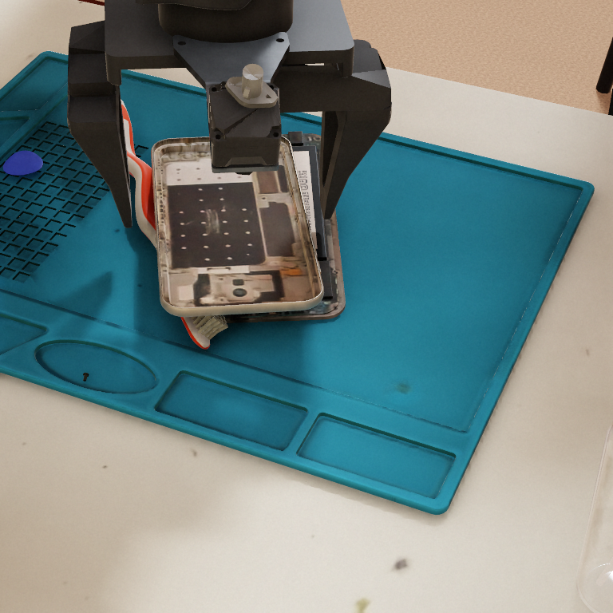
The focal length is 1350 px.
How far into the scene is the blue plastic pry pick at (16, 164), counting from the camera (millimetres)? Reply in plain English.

Roughly 690 mm from the viewpoint.

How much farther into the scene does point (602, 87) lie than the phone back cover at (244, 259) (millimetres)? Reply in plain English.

Depth difference is 1452 mm.

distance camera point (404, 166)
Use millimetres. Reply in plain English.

691 mm.

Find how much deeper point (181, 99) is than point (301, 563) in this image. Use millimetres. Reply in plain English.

Point (181, 99) is farther by 232 mm.

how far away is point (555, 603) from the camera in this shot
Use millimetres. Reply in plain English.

About 492 mm from the camera.

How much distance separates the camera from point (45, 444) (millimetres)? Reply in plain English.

552 mm from the camera.

